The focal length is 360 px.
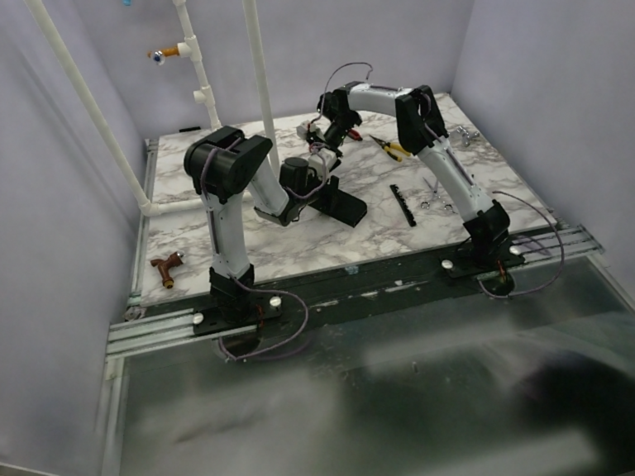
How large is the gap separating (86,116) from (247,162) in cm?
61.1

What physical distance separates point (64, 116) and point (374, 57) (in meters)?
0.97

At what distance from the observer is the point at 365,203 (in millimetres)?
1027

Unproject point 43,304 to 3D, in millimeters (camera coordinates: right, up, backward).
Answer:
(-477, -116, -632)

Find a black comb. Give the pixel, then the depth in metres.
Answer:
[402,205], 1.042 metres

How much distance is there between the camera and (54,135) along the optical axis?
767 millimetres

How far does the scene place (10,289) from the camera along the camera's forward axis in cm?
56.3

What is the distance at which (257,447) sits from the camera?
669 millimetres

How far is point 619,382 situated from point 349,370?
1.742 ft

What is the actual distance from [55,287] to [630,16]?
1260 millimetres

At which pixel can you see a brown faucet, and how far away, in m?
(174, 260), 0.914 m

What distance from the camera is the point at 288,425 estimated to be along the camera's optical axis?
69.1cm

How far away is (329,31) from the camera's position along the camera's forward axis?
1182mm

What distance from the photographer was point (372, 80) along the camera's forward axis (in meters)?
1.34

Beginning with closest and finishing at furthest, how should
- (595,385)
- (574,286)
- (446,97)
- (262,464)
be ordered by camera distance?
(262,464) < (595,385) < (574,286) < (446,97)

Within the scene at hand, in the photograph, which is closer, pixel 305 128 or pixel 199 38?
pixel 305 128

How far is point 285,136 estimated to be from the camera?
128.3 centimetres

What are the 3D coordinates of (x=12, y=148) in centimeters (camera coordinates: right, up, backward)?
(-52.9, 15.6, -63.0)

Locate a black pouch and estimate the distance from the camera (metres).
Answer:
(348, 205), 1.023 metres
